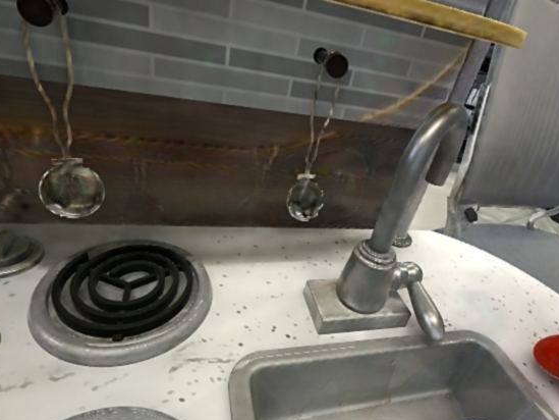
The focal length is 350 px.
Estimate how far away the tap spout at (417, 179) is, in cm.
26.1
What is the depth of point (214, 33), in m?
0.265
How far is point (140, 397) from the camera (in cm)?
22.6
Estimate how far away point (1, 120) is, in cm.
28.6
